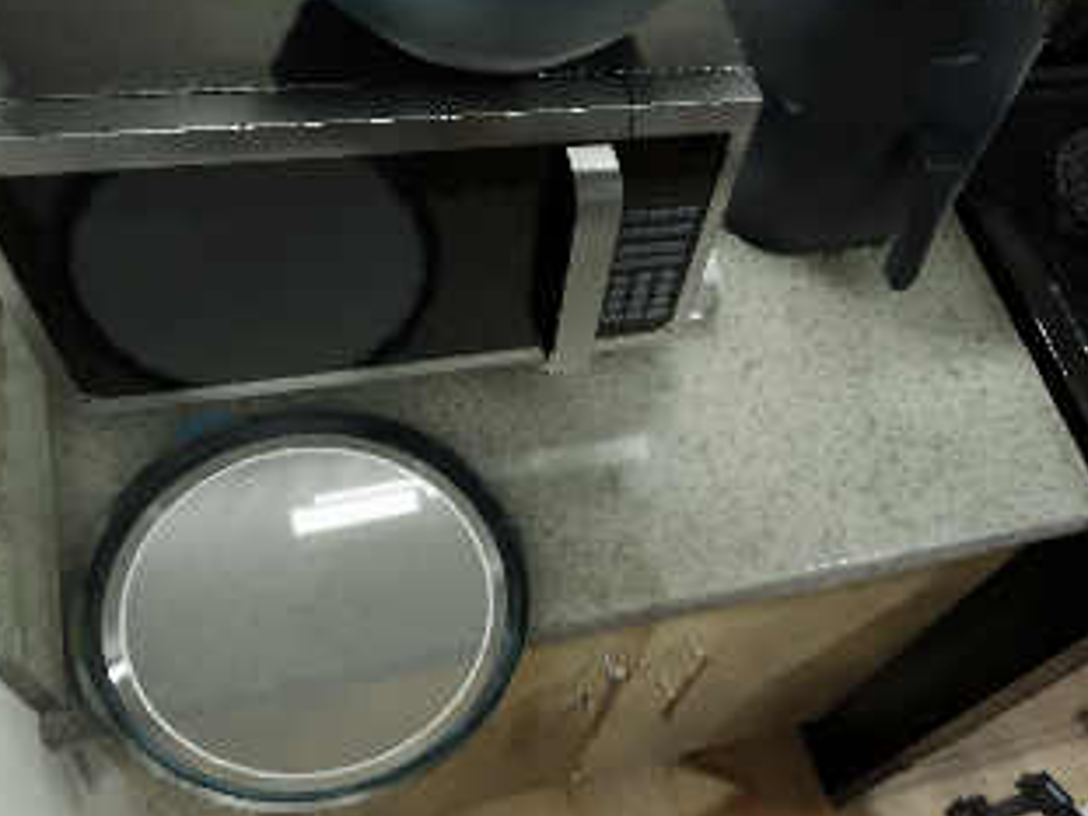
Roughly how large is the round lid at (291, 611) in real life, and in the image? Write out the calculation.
Real span ≈ 30.9 cm
Endpoints: (69, 611), (528, 611)
Span in pixels = 528 - 69 = 459 px
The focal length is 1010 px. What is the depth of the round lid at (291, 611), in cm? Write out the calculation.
Depth = focal length · real span / span in pixels = 1010 · 30.9 / 459 = 68.0 cm
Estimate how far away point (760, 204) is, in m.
0.925
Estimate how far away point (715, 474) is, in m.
0.853
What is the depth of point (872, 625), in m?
1.159
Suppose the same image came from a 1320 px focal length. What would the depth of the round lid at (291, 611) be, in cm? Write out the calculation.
Depth = focal length · real span / span in pixels = 1320 · 30.9 / 459 = 88.9 cm
